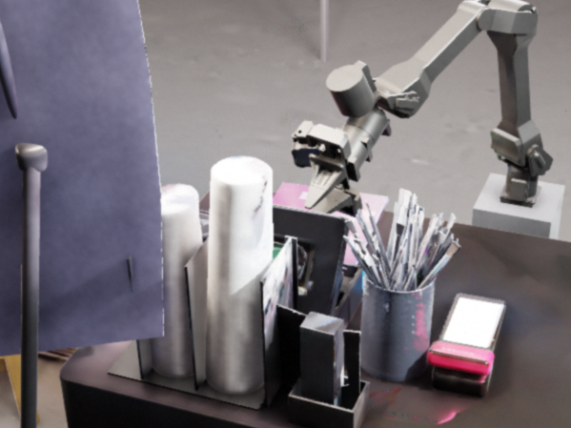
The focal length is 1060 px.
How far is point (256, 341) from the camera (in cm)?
147.6
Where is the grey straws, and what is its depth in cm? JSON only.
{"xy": [444, 247], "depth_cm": 145.7}
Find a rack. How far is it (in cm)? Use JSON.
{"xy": [132, 360], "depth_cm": 158.7}
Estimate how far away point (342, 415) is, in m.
1.416
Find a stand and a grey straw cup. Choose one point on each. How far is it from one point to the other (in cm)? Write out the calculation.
Stand: pixel (17, 42), depth ≈ 138.5 cm
Grey straw cup: pixel (389, 331), depth ≈ 148.9 cm
Difference in the image plane ≈ 63.2 cm
Depth difference = 148.9 - 138.5 = 10.4 cm
Total distance = √(difference in the image plane² + depth difference²) = √(63.2² + 10.4²) = 64.0 cm
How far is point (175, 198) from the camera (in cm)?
143.4
